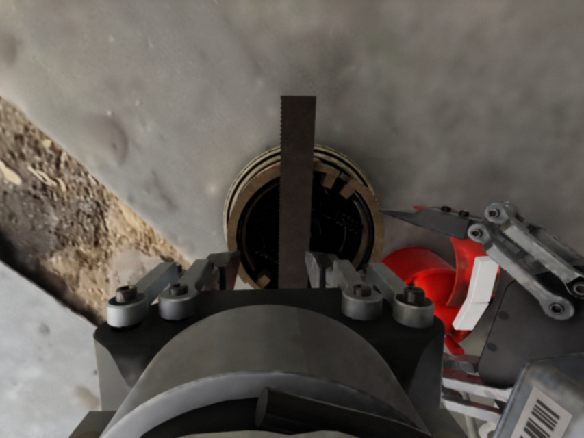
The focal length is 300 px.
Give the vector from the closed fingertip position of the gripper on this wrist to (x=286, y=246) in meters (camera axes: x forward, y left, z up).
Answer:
(0.043, -0.008, 0.002)

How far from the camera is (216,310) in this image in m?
0.087

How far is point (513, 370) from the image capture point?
0.524 ft

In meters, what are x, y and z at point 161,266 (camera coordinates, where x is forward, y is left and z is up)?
(0.106, 0.048, -0.018)

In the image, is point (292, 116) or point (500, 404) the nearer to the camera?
point (500, 404)

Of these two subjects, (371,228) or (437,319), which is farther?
(371,228)

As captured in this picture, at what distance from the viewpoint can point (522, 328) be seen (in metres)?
0.155

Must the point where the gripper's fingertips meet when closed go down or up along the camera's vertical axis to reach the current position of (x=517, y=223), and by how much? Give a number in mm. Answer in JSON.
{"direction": "up", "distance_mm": 22}

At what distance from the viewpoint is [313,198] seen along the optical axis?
0.913 ft

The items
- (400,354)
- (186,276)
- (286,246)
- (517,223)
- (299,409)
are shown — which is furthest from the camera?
(286,246)

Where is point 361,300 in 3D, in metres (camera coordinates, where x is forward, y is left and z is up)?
(0.080, -0.018, -0.022)

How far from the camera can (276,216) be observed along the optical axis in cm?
26.9

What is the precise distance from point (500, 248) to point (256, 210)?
164 mm

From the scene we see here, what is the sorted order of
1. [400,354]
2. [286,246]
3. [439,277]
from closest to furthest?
[400,354] < [286,246] < [439,277]

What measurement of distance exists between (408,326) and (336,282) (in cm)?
3.7

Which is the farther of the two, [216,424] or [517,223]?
[517,223]

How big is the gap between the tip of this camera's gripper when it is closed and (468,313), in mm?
158

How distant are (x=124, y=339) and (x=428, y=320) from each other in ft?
0.249

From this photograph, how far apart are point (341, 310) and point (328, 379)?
0.174 ft

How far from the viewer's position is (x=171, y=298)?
78 millimetres

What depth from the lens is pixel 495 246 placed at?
0.510 ft

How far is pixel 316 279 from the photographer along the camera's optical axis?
14.6cm

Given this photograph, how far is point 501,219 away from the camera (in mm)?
158

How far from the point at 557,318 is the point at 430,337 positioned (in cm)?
11.0

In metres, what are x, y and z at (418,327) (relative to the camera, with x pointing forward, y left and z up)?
(0.077, -0.032, -0.028)

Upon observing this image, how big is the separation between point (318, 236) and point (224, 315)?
205 mm

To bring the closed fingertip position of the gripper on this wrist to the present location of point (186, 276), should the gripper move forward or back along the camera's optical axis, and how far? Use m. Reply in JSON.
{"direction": "back", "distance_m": 0.099}
